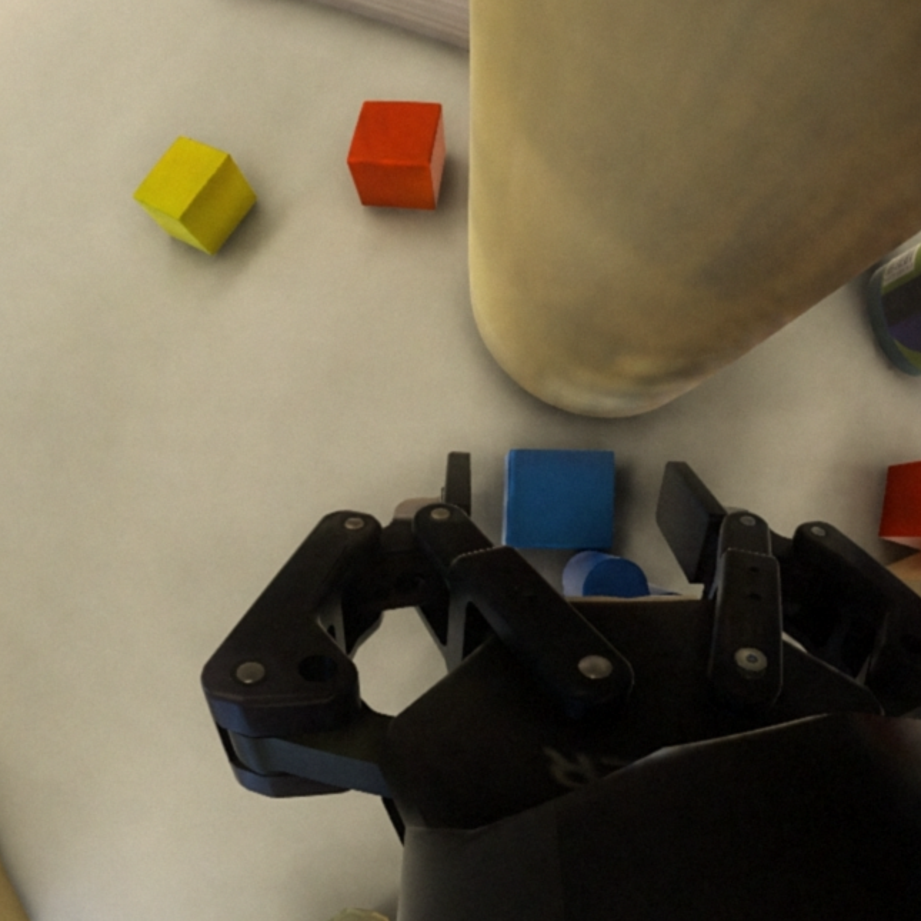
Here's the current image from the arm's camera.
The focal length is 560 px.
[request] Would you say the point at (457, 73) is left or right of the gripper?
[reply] left
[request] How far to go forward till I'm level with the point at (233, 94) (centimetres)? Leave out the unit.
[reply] 9.5
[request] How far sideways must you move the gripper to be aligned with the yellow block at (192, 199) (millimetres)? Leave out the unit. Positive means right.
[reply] -129
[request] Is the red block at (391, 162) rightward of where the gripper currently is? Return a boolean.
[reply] false
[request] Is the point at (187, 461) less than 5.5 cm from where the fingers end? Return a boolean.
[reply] false
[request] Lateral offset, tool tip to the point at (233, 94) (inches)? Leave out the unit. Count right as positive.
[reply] -5.6
